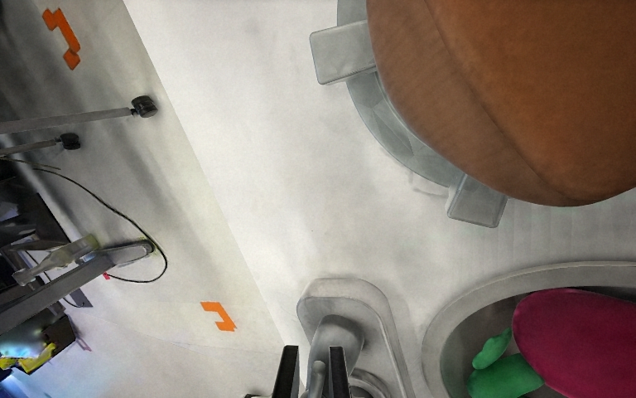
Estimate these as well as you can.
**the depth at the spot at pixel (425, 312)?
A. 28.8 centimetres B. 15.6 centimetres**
B

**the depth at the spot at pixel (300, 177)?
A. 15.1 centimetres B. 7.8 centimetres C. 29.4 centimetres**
A

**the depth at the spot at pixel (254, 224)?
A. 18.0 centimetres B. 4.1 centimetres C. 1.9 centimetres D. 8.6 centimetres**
A

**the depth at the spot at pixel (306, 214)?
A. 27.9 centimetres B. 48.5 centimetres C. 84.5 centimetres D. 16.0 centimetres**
D

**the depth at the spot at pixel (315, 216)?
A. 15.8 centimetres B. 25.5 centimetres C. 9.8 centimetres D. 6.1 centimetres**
A

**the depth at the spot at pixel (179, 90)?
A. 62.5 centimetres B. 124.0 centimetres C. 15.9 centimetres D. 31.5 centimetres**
C

